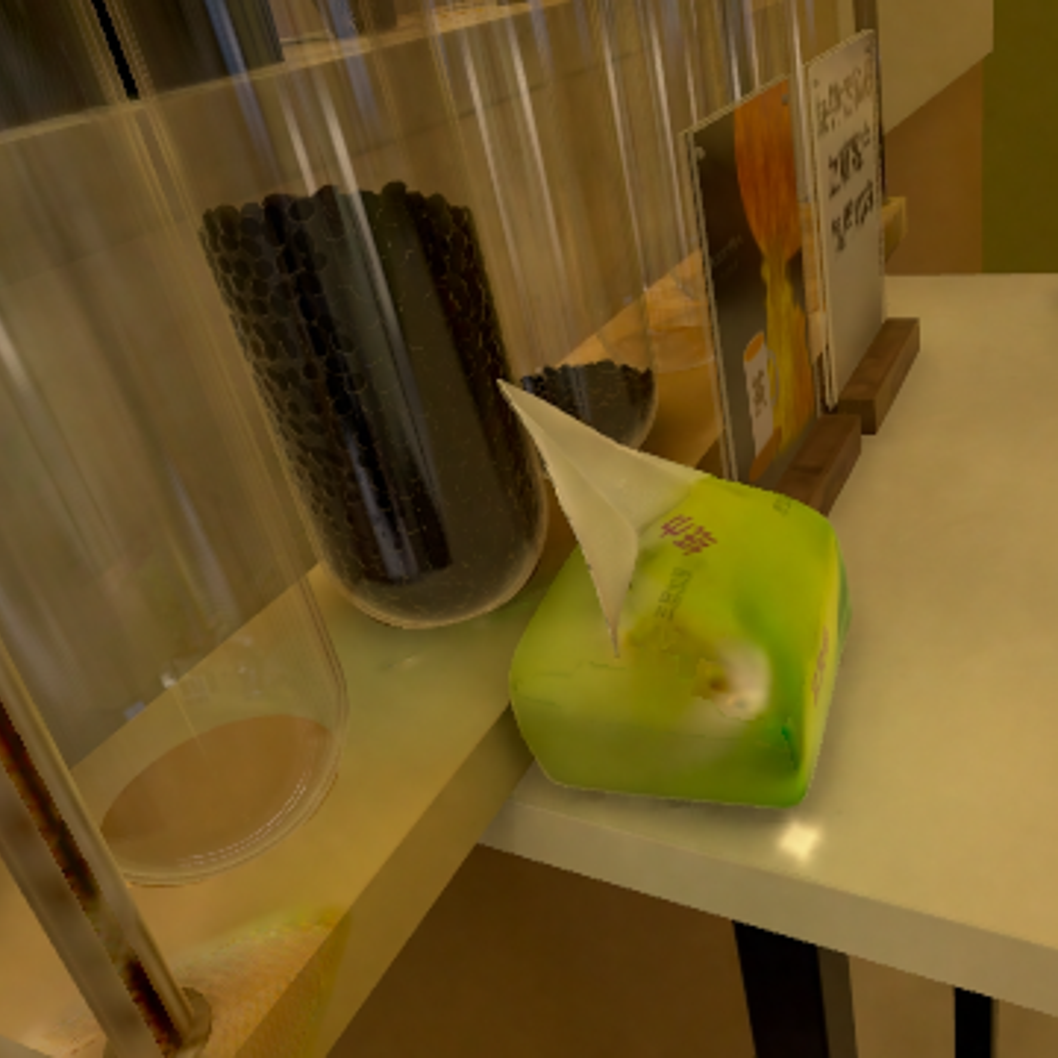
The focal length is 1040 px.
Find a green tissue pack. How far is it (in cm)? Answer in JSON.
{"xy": [671, 589], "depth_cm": 34.1}
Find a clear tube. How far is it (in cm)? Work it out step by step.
Pixel: (448, 509)
Opposite edges: (230, 331), (484, 235)
Size in pixels = √((484 − 230)² + (331 − 235)²) = 272 px
True size ≈ 9.5 cm
Distance = focal length × true size / size in pixels = 1040 × 9.5 / 272 = 36.3 cm
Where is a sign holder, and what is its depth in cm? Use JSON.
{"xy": [736, 221], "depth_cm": 43.1}
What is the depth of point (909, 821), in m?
0.340
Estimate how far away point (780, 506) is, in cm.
38.0
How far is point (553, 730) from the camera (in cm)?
34.6
